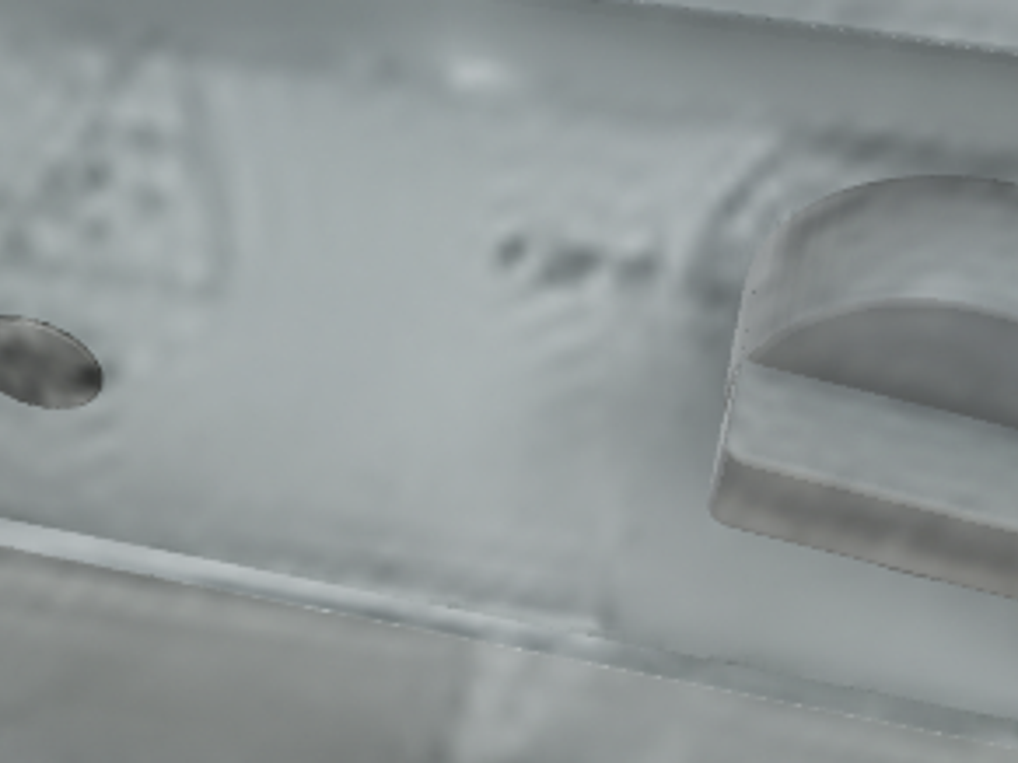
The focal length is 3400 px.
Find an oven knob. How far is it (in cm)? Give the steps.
Position in the image: (953, 358)
Endpoints: (918, 576), (1014, 185)
Span in the image = √((1014 − 918)² + (576 − 185)²) = 403 px
Physical span ≈ 3.4 cm
Depth = focal length × physical span ÷ span in the image = 3400 × 3.4 ÷ 403 = 28.7 cm
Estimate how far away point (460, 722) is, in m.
0.364
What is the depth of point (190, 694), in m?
0.371
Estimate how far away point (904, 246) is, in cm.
28.0
